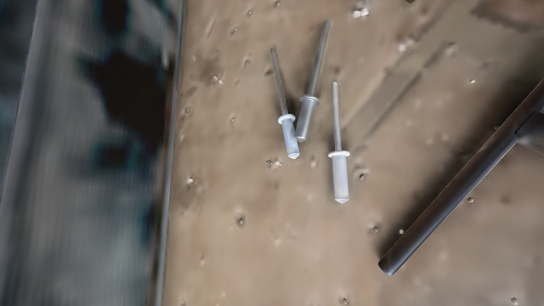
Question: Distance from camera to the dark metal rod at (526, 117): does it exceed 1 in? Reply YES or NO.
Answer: YES

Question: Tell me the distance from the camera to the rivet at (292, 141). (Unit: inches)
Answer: It's 2.9 in away.

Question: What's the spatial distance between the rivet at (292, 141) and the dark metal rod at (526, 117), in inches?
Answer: My estimate is 2.1 in.

